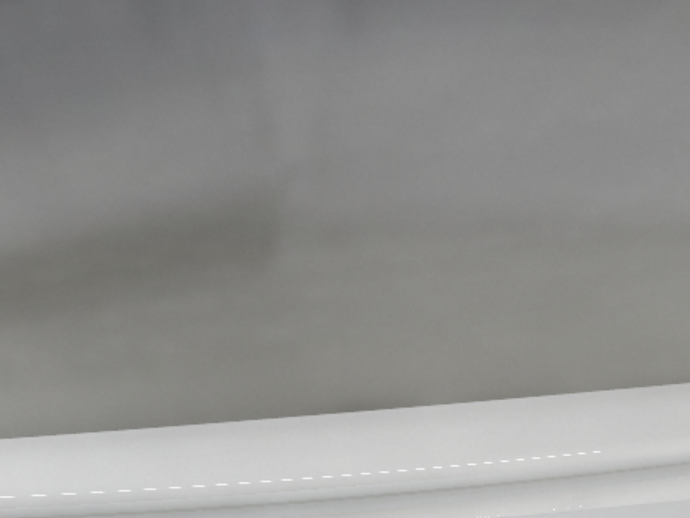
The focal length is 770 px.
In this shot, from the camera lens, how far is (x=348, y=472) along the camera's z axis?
0.158 m

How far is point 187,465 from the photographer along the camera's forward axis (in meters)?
0.159

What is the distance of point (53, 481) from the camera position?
0.517 feet

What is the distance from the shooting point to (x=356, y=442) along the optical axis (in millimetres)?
161

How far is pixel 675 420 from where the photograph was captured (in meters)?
0.162

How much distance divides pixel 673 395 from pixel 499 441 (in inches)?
1.74

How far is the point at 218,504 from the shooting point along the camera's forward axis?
6.20 inches

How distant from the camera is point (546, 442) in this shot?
16.0 centimetres

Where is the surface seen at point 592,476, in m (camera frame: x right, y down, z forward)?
(0.056, 0.048, 0.162)

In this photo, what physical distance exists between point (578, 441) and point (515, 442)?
0.048 ft

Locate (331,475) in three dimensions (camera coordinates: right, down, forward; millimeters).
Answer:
(-3, 45, 158)

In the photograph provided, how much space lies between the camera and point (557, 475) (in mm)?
159

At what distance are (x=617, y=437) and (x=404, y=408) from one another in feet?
0.159

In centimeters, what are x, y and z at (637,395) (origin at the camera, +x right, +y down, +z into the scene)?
(6.7, 3.0, 16.6)

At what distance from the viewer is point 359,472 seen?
0.517ft
